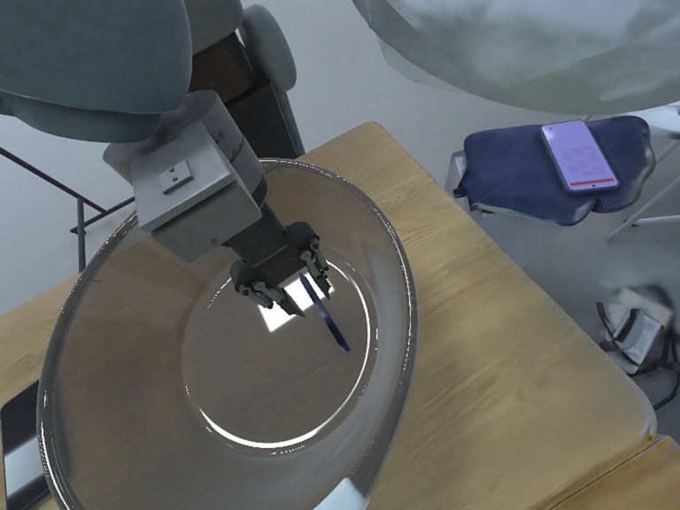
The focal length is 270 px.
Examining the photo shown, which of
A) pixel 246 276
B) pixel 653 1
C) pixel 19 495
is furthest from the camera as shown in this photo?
pixel 19 495

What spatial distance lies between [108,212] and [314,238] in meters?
1.90

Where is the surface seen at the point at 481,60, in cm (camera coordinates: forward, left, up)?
(13.0, -6.7, 9.3)

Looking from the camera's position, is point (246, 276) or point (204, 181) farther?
point (246, 276)

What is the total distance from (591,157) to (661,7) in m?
0.50

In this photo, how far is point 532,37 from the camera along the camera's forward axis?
0.360 feet

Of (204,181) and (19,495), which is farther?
(19,495)

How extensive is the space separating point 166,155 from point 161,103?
2.6 cm

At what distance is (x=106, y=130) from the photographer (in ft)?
0.43

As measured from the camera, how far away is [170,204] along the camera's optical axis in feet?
0.36

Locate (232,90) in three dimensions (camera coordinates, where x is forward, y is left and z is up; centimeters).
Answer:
(49.0, 19.4, 29.5)

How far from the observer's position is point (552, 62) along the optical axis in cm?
11.7

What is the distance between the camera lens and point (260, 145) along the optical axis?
0.62m

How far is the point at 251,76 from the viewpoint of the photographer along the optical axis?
49.7 centimetres

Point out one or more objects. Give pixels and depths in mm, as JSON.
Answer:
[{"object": "purple smartphone", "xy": [576, 164], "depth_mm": 473}, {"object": "dark blue pen", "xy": [339, 338], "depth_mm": 361}]

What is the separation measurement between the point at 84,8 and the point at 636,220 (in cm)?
139.0

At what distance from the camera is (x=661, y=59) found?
4.16 inches

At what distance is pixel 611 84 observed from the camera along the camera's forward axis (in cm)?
12.2
